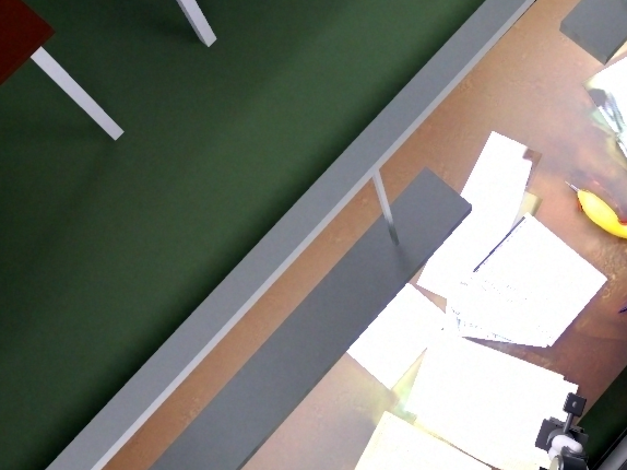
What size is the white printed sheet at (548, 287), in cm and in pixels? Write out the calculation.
True size ≈ 24.7 cm
Edges: (497, 243), (578, 312)
Apparent size = sqrt((578 - 497)^2 + (312 - 243)^2) = 106 px
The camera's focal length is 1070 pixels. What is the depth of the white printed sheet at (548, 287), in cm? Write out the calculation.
Distance from the camera = focal length * true size / apparent size = 1070 * 24.7 / 106 = 249.3 cm
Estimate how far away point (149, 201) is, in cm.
347.1
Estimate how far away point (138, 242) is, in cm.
343.4
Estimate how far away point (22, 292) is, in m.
3.40
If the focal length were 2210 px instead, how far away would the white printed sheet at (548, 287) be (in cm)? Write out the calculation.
Distance from the camera = focal length * true size / apparent size = 2210 * 24.7 / 106 = 515.0 cm
